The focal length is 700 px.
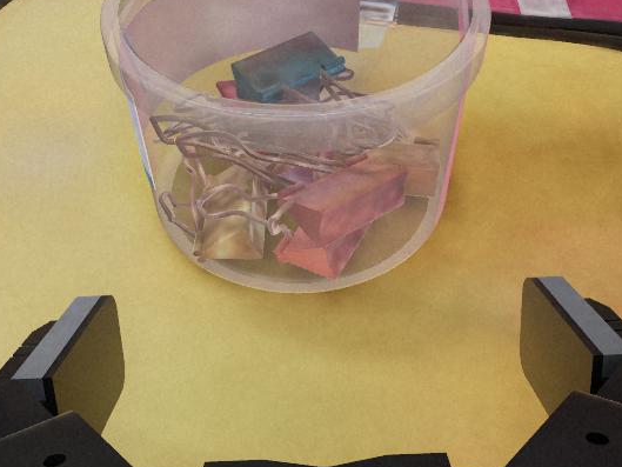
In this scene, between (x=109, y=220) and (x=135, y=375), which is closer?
(x=135, y=375)

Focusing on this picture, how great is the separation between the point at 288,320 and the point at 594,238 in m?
0.097

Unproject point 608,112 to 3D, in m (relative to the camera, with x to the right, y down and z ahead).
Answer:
(0.108, -0.044, 0.255)

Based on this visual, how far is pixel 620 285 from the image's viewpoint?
20.2 cm

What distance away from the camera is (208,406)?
0.580ft

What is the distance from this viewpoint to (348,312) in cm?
19.6

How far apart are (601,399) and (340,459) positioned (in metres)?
0.091

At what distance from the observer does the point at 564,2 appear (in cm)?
30.5

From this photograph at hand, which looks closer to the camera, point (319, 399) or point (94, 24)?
point (319, 399)

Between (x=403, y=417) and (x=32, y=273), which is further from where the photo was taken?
(x=32, y=273)

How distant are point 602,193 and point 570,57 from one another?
7.8 cm

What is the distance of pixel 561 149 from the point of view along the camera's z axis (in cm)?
24.1

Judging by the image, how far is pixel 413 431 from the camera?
172mm

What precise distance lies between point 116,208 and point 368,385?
0.328 ft

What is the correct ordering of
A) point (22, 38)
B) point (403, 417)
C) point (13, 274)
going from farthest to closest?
point (22, 38), point (13, 274), point (403, 417)

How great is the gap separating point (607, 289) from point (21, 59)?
0.232m

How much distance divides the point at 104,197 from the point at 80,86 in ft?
0.210

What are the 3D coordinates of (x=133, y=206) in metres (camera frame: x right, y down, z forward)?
(-0.057, -0.009, 0.225)

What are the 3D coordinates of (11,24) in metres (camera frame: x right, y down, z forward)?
(-0.128, -0.089, 0.299)

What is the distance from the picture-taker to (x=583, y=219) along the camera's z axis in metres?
0.219

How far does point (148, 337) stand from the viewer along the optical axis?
19.1 centimetres

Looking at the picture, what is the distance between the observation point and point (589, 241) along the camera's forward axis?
21.3 centimetres

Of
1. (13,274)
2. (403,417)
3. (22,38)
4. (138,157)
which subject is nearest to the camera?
(403,417)
